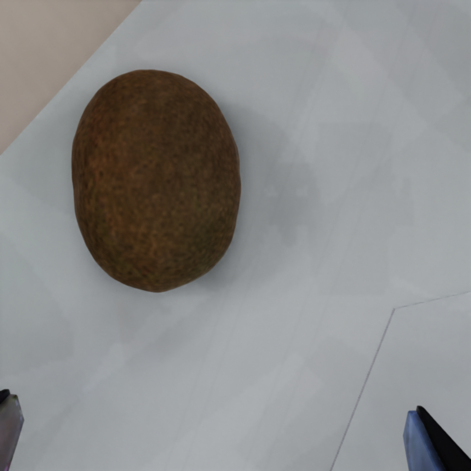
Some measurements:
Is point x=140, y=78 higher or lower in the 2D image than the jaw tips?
higher

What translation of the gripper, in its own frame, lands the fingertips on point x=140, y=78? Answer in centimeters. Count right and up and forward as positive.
(-2.7, 5.4, 8.1)

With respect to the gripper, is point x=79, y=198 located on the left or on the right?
left

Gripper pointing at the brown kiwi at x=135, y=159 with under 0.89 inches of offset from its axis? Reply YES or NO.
NO

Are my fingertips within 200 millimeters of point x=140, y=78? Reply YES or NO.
YES

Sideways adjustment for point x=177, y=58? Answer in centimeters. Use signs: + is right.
-2.3

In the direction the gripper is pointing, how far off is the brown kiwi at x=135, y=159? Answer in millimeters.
62

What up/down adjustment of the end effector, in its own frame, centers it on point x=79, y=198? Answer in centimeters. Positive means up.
2.2

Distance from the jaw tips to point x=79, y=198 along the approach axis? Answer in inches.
2.5

